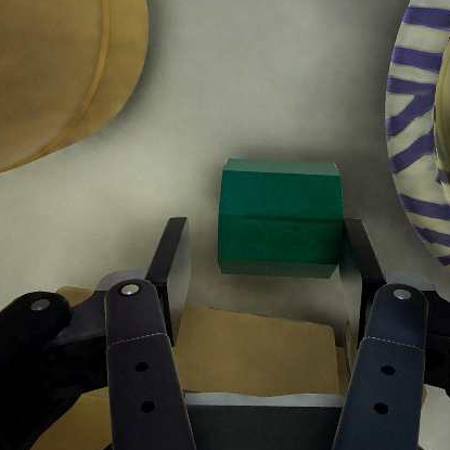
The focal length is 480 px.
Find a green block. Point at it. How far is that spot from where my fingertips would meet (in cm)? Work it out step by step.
Where the fingertips would meet: at (264, 242), depth ≈ 16.0 cm
Green block: at (254, 209), depth ≈ 15.1 cm
Ahead = object depth - fingertip depth = 15.1 - 16.0 = -0.9 cm
Right of the fingertips ≈ -0.3 cm
Down from the fingertips ≈ -1.1 cm
Distance = √(ahead² + right² + down²) = √((-0.9)² + (-0.3)² + (-1.1)²) = 1.5 cm
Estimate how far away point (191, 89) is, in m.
0.177
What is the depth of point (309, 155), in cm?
18.4
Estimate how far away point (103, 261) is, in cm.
19.7
